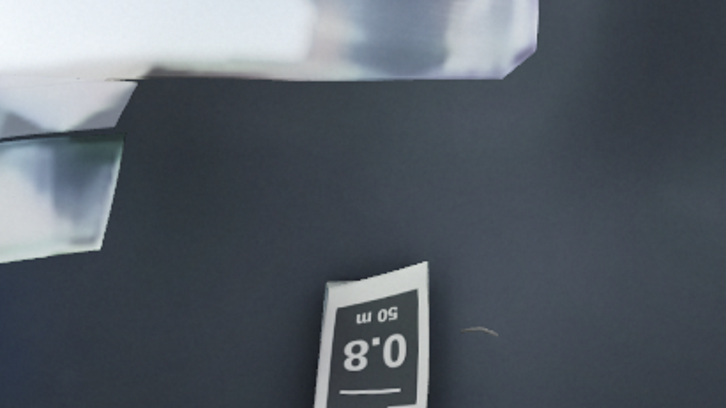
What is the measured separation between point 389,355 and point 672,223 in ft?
0.31

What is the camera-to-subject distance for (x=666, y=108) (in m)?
0.36

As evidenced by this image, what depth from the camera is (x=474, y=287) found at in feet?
1.11

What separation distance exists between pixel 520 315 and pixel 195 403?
0.09m

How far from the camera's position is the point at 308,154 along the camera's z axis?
1.182ft

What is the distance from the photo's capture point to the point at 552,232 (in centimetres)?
34.4

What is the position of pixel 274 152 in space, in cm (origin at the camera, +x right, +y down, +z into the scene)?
(-2.7, -1.6, 36.1)

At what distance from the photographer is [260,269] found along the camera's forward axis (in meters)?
0.34

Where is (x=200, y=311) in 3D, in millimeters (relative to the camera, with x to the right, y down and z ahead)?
(-46, 31, 340)

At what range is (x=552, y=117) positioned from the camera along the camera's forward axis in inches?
14.19

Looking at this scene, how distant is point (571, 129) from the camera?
1.175ft

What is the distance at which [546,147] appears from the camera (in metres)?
0.36

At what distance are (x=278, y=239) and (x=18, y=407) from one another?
86mm

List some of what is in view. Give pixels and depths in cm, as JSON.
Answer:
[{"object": "small translucent packet", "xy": [6, 205], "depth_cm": 35.7}, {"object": "clear plastic packet", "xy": [260, 0], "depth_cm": 38.4}, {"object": "small white box", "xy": [368, 359], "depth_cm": 31.6}]
